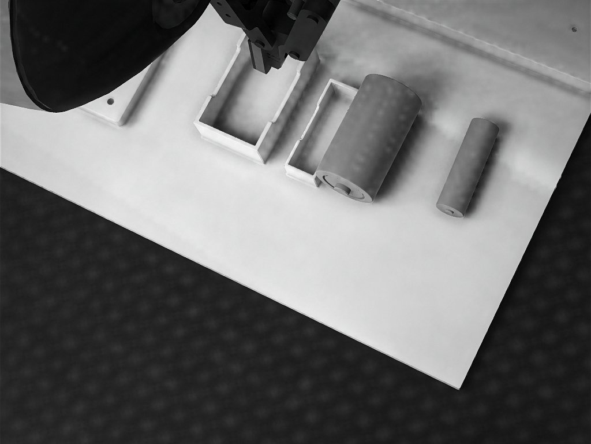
distance from the thin gray rod at [473, 155] to the thick gray cylinder at [390, 123]	0.045m
pixel [254, 358] depth	0.545m
lens-to-thin gray rod at [473, 155] distance	0.534m
depth at the thick gray cylinder at [390, 123]	0.530m
pixel [575, 237] to pixel [24, 247] dist	0.292m
estimated depth of pixel [575, 237]	0.536m
depth to pixel [78, 36]	0.221m
pixel [269, 319] depth	0.549m
